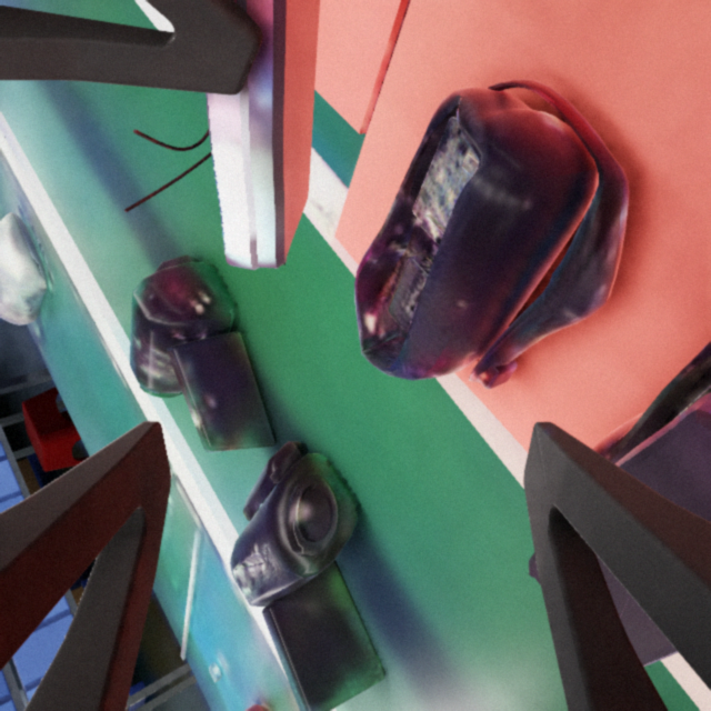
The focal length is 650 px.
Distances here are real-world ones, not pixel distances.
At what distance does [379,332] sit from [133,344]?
28.9 cm

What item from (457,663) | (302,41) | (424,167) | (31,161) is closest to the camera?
(302,41)

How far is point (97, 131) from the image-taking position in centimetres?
60.9

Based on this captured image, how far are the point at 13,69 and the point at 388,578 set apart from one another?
0.359 metres

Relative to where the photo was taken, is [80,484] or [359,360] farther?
[359,360]

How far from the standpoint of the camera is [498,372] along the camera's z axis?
9.43 inches

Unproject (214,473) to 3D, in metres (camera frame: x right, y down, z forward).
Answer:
(-0.132, 0.111, 0.615)

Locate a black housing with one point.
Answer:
[452, 304]

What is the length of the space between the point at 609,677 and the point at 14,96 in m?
0.922

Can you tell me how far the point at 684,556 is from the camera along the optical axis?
0.222ft

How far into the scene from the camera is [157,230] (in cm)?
55.9

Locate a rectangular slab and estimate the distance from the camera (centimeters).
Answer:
(273, 186), 15.7 centimeters

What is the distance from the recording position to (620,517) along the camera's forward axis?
79mm

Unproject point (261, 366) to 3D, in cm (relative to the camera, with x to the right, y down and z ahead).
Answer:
(-6.8, 0.8, 47.3)

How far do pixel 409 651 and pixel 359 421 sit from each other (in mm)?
156

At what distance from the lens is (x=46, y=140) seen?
0.752m

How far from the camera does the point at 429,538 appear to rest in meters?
0.366

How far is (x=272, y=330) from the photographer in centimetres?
44.4

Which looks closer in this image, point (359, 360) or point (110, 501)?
point (110, 501)
